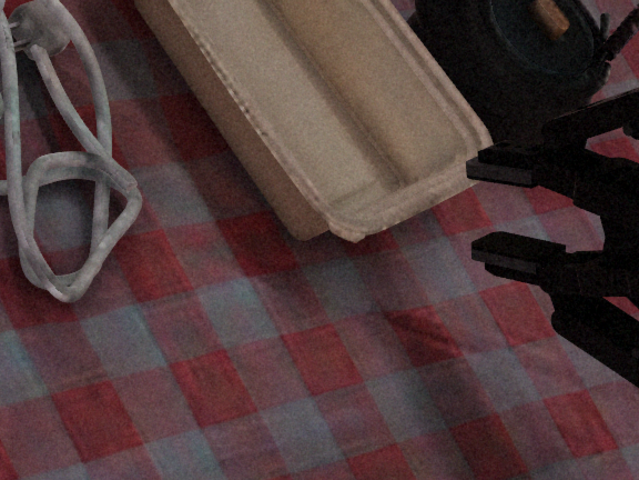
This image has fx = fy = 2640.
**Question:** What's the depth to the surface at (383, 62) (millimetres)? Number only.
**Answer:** 1238

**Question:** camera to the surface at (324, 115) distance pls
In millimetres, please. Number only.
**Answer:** 1240

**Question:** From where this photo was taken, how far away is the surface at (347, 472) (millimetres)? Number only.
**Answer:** 1132

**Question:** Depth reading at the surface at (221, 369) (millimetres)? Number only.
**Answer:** 1127

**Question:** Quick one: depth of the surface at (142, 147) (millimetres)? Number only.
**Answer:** 1175

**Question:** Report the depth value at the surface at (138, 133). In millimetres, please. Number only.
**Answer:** 1178

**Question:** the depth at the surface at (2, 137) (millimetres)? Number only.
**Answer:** 1136

